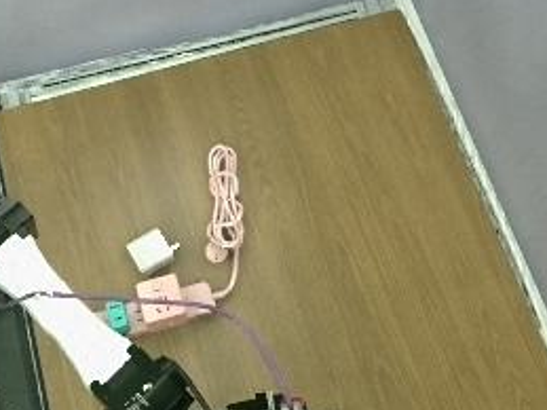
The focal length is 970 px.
1. Quick one: depth of the white plug adapter at x=151, y=244?
(A) 3.16m
(B) 1.45m
(C) 0.66m
(D) 6.88m
(B) 1.45m
2. What depth would a depth sensor at the camera report for the spot at pixel x=148, y=216?
(A) 0.45m
(B) 0.82m
(C) 1.49m
(C) 1.49m
3. How far into the scene is the spot at pixel x=429, y=241, counting from the camera?
(A) 2.48m
(B) 0.91m
(C) 0.55m
(D) 1.50m
(D) 1.50m
4. Let me know the depth of the pink cord at x=220, y=250.
(A) 2.33m
(B) 1.46m
(B) 1.46m
